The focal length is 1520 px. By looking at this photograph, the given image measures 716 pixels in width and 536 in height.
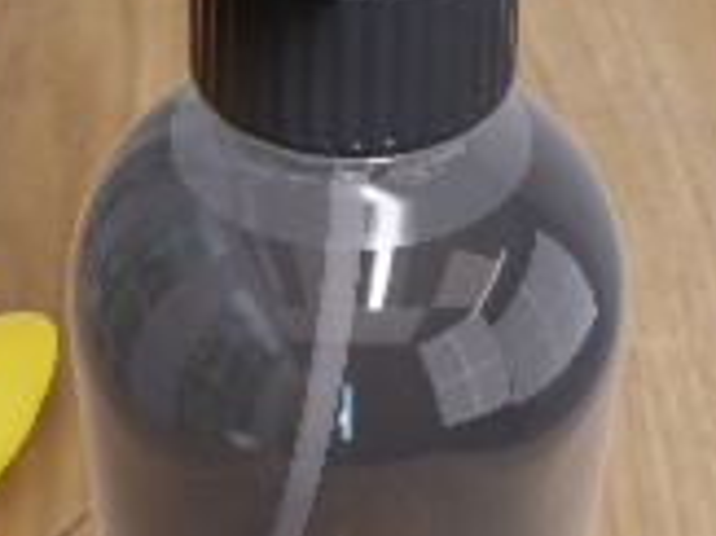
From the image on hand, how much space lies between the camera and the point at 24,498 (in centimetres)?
33.2

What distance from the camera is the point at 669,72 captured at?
0.45 meters

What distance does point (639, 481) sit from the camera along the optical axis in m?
0.34

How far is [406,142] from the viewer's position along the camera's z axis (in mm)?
139

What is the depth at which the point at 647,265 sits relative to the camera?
0.39 m

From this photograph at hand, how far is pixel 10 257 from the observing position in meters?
0.39

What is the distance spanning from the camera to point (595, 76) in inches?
17.75
